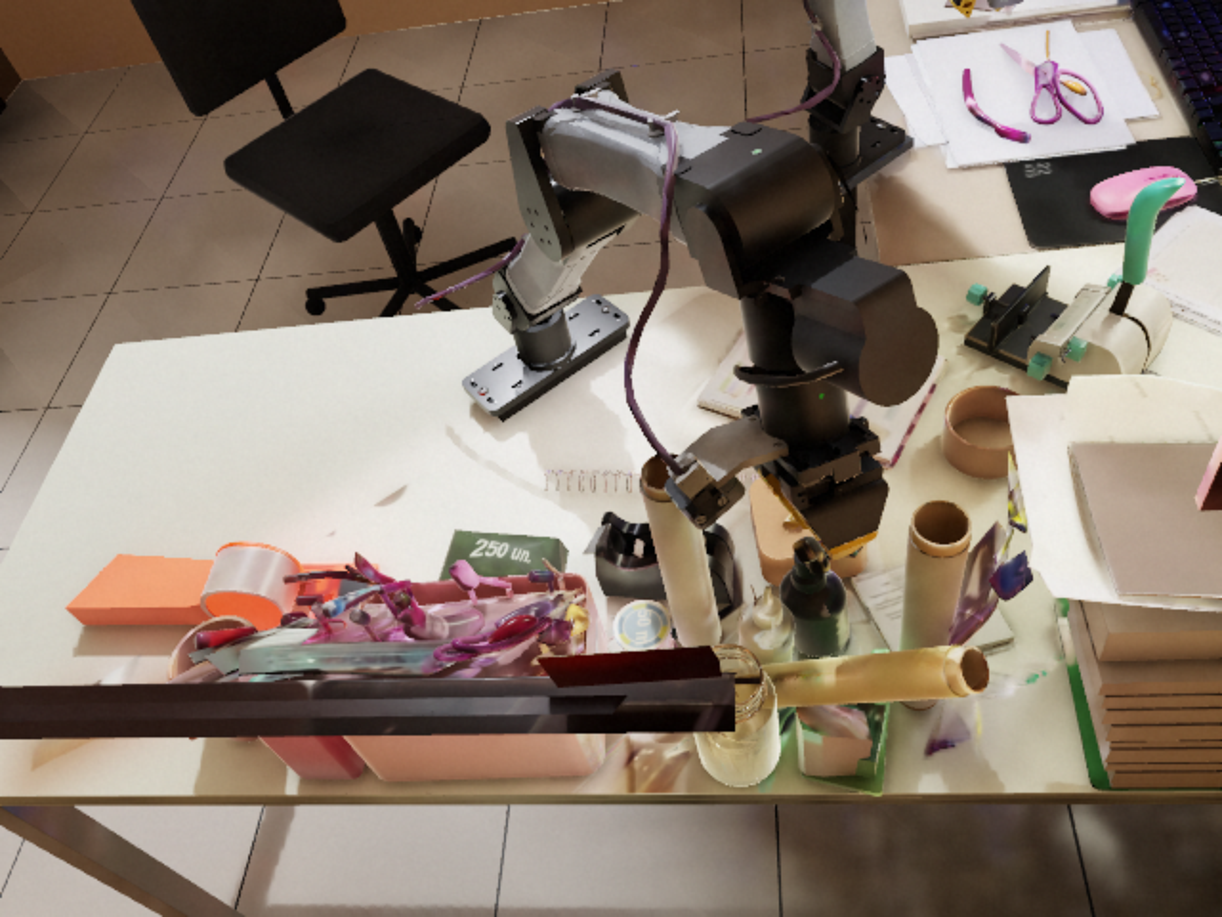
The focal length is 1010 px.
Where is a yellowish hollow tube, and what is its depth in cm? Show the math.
Location: (879, 684)
Edges: (874, 653), (878, 702)
Apparent size = √((878 - 874)² + (702 - 653)²) = 49 px
True size ≈ 3.4 cm
Distance from the camera = focal length × true size / apparent size = 1010 × 3.4 / 49 = 70.1 cm
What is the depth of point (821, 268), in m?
0.563
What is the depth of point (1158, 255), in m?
1.119
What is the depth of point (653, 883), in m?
1.508
